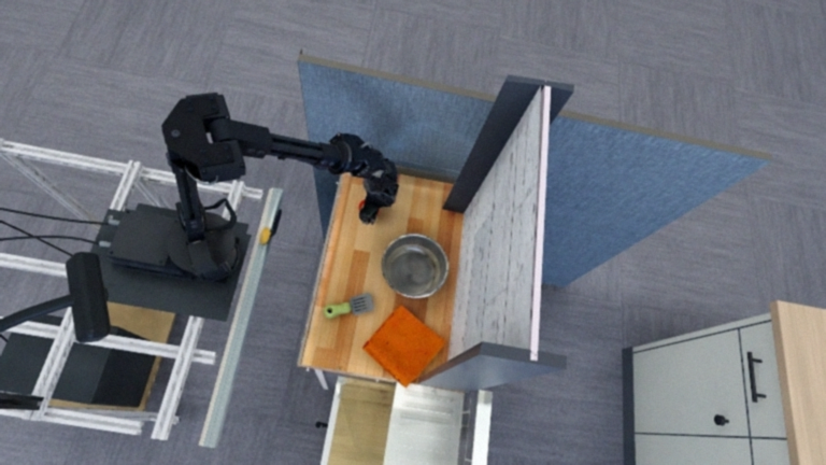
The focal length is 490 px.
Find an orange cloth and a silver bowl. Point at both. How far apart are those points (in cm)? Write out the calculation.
Orange cloth: at (400, 346), depth: about 86.6 cm
Silver bowl: at (425, 276), depth: about 92.5 cm
Offset across the image: about 12.6 cm
Depth offset = 92.5 - 86.6 = 5.9 cm
Straight-line distance = sqrt(offset across the image^2 + depth offset^2) = sqrt(12.6^2 + 5.9^2) = 13.9 cm
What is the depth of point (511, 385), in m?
1.471
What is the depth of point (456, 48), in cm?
190.1
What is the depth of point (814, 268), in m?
1.768
